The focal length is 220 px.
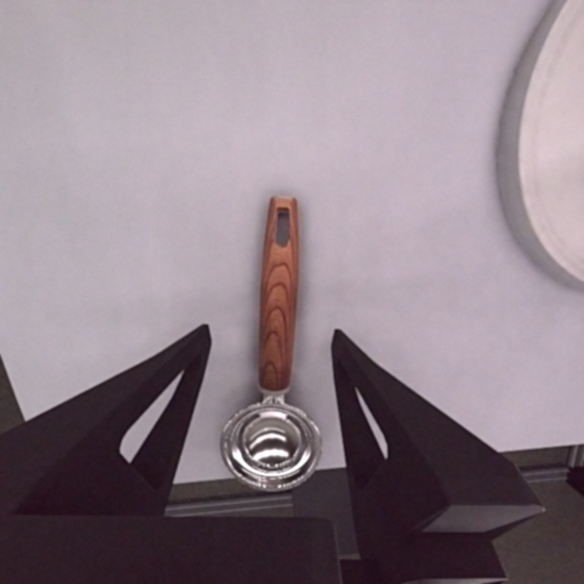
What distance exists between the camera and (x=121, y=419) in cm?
5.5

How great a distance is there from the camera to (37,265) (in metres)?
0.140

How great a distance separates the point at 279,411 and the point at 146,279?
0.128 meters

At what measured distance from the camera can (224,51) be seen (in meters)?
0.120

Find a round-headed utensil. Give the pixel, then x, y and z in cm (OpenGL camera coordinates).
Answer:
[271,440], at (-1.6, -11.5, -16.9)

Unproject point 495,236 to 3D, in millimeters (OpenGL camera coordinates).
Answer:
(137, 37, -146)

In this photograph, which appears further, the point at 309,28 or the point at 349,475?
the point at 309,28

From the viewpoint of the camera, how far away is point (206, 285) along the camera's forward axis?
14.6 cm

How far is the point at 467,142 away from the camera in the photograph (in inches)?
5.27

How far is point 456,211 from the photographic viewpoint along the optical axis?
5.58 inches

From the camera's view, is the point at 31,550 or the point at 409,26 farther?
the point at 409,26

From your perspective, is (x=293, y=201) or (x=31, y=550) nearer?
(x=31, y=550)

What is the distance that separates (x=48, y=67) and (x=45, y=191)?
6.5 centimetres

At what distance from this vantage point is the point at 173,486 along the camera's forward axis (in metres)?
0.912

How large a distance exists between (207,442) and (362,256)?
182mm

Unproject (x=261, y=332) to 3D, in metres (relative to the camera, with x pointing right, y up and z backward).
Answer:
(-0.019, -0.025, -0.136)

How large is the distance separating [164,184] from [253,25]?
9.9 cm

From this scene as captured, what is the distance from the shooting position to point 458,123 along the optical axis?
0.431 feet
